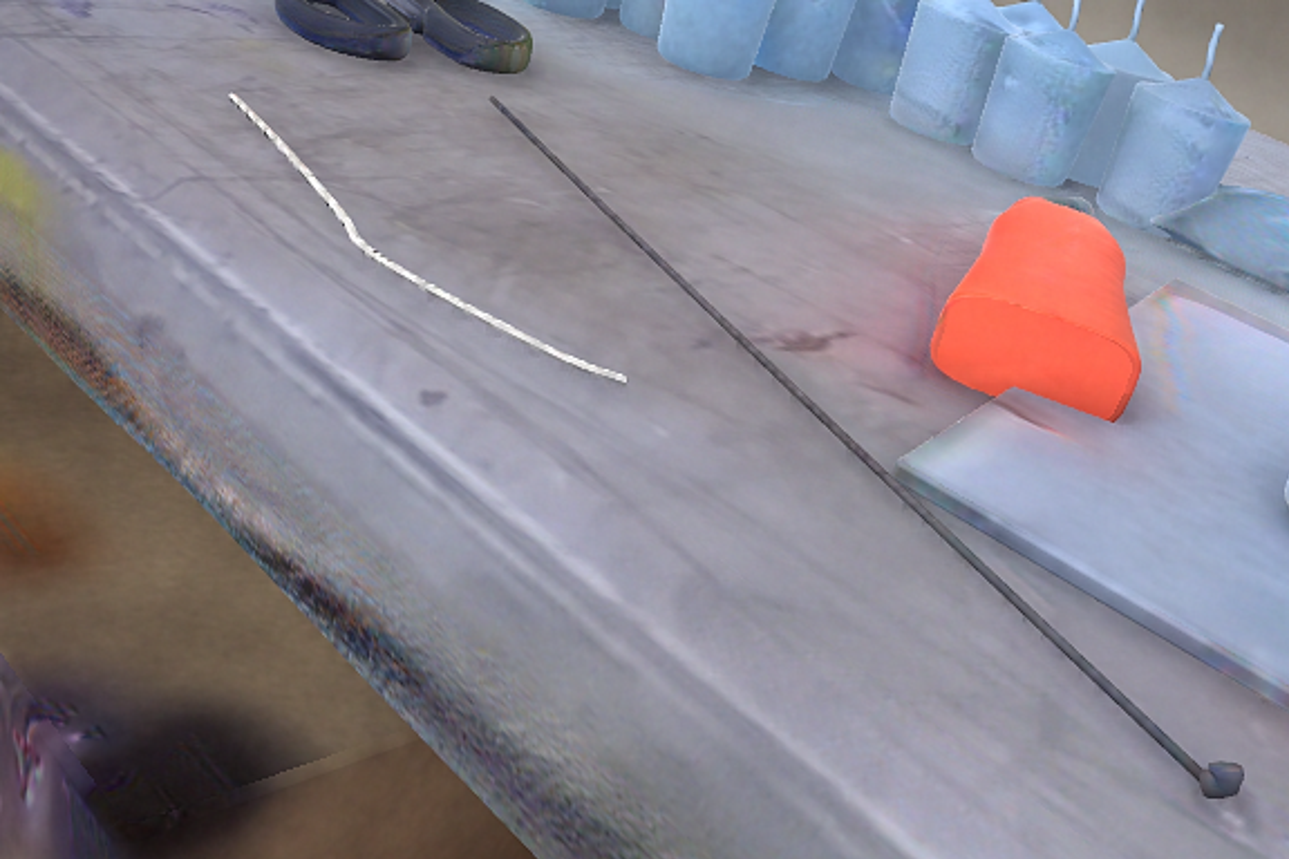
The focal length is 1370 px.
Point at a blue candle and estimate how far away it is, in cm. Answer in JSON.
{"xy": [1178, 130], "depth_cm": 42.5}
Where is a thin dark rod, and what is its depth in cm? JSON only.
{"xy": [1231, 775], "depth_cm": 17.7}
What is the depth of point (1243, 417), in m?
0.302
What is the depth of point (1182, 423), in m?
0.288
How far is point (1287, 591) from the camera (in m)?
0.232
